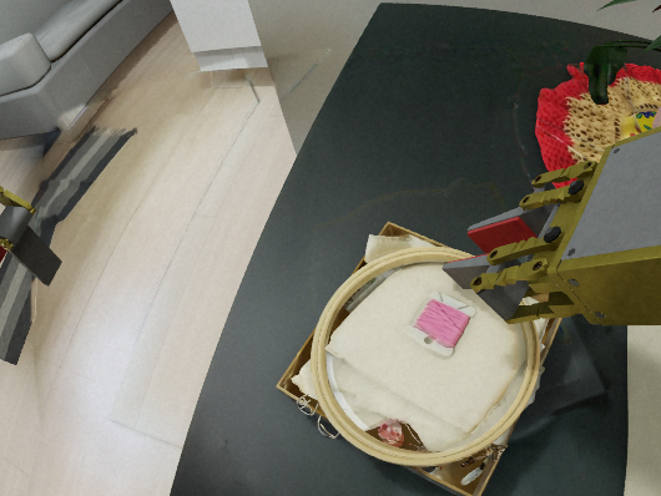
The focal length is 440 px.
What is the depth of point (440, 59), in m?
0.546
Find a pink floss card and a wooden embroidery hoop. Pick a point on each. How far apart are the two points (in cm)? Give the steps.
Pink floss card: pixel (437, 323), depth ~ 29.8 cm
Wooden embroidery hoop: pixel (329, 408), depth ~ 27.9 cm
Offset in the image plane ~ 9.0 cm
Depth offset = 29.8 - 27.9 = 1.9 cm
Total distance = sqrt(offset in the image plane**2 + depth offset**2) = sqrt(9.0**2 + 1.9**2) = 9.2 cm
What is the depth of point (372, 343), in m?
0.301
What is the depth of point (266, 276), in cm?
39.8
